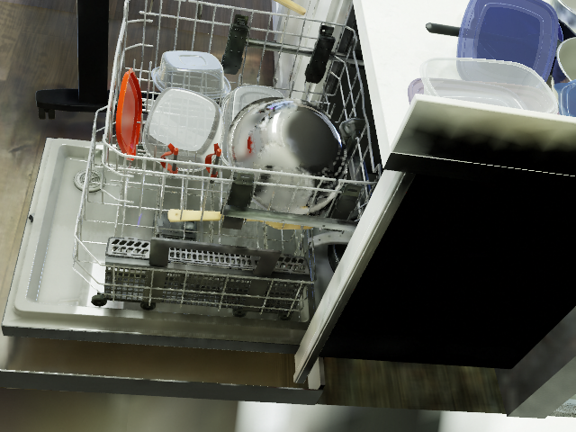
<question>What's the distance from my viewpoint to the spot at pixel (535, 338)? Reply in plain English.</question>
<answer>Maybe 1.70 metres.</answer>
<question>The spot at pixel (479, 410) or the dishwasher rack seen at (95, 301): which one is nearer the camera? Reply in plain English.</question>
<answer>I'd say the dishwasher rack seen at (95, 301).</answer>
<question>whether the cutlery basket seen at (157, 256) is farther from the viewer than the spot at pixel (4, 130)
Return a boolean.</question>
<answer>False</answer>
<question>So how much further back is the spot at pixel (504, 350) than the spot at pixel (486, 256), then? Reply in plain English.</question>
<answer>It's 0.33 metres deeper.</answer>
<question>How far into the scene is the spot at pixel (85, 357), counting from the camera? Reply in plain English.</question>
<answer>1.71 metres from the camera.</answer>
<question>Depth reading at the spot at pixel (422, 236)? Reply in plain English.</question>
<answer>About 1.35 metres.</answer>
